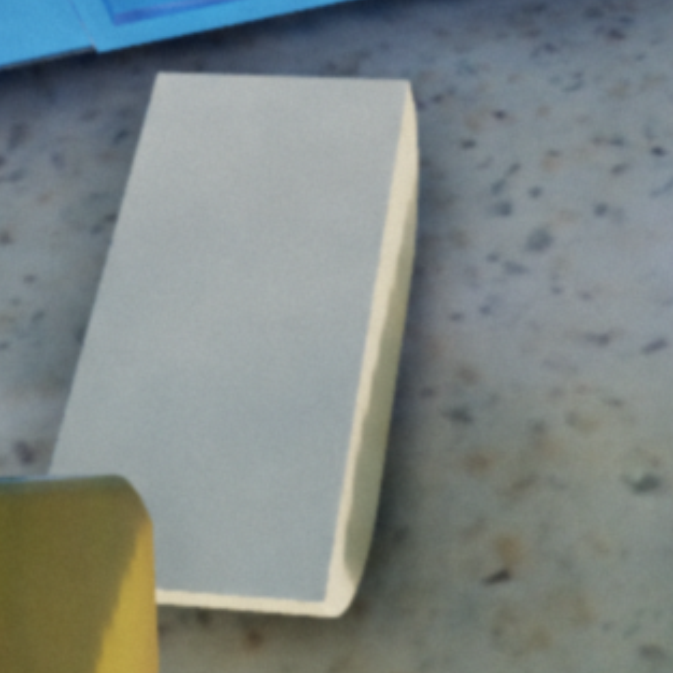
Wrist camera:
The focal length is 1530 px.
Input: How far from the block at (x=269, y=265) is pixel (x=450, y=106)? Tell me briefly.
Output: Pixel (x=450, y=106) and the block at (x=269, y=265) are 48 mm apart.
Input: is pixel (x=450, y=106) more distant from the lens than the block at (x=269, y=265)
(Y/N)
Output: Y.
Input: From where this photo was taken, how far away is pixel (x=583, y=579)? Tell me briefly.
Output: The picture puts pixel (x=583, y=579) at a depth of 176 mm.
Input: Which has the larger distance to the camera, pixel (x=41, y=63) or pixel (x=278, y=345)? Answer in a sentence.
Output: Of pixel (x=41, y=63) and pixel (x=278, y=345), the camera is farther from pixel (x=41, y=63).
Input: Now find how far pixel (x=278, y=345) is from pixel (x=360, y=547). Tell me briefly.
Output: The distance from pixel (x=360, y=547) to pixel (x=278, y=345) is 24 mm.
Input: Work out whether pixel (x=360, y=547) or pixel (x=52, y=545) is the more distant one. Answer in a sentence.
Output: Of pixel (x=360, y=547) and pixel (x=52, y=545), the one sitting further away is pixel (x=360, y=547).
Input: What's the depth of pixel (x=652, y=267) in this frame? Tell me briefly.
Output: Pixel (x=652, y=267) lies at roughly 192 mm from the camera.
